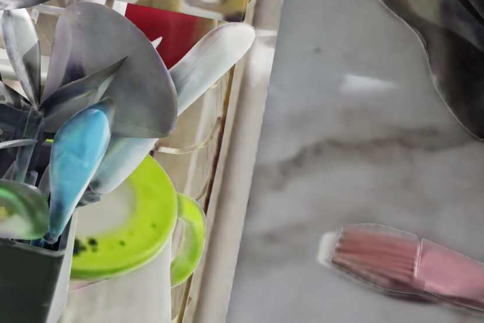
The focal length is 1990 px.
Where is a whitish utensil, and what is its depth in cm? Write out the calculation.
Position in the image: (188, 70)
Opposite edges: (193, 47), (220, 76)
Span in the image = √((220 − 193)² + (76 − 47)²) = 40 px
Actual span ≈ 1.2 cm
Depth = focal length × actual span ÷ span in the image = 1990 × 1.2 ÷ 40 = 59.7 cm
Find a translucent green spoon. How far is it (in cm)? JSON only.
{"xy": [29, 212], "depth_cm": 59.4}
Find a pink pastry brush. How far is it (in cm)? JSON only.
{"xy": [437, 272], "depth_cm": 95.5}
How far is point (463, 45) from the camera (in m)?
1.09
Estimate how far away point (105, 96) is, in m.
0.60
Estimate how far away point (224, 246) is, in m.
0.94
